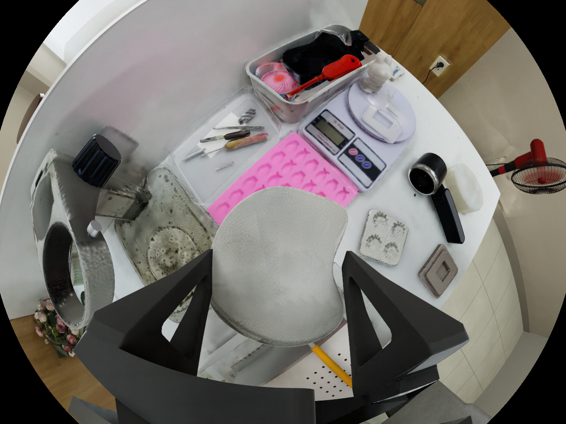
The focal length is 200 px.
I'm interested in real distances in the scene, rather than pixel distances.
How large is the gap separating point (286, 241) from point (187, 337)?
75mm

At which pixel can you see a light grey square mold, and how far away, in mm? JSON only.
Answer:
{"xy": [380, 247], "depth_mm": 288}

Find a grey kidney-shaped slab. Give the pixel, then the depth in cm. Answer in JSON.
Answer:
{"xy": [279, 266], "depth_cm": 10.7}

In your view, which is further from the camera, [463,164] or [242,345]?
[463,164]

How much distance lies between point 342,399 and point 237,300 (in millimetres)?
76

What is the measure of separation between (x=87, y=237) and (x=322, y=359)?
0.212 metres

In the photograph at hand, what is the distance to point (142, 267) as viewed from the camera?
0.273 m

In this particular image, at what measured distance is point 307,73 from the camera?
0.278 meters

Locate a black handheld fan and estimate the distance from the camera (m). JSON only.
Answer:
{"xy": [427, 175], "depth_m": 0.259}

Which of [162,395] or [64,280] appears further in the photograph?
[64,280]

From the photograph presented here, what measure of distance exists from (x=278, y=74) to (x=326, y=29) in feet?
0.481

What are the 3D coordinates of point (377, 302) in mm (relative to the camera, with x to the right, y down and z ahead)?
(37, 35, 67)

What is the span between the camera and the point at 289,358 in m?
0.164

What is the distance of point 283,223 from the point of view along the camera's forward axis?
11.0 centimetres

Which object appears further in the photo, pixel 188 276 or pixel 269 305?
pixel 269 305

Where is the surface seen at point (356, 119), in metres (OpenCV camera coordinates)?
(0.121, -0.152, 0.296)

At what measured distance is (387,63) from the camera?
0.230 metres

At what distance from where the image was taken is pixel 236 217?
0.111 m

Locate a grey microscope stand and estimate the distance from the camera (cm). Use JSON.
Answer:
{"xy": [163, 216], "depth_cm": 28.4}

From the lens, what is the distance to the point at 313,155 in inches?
12.07

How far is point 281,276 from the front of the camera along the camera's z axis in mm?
107
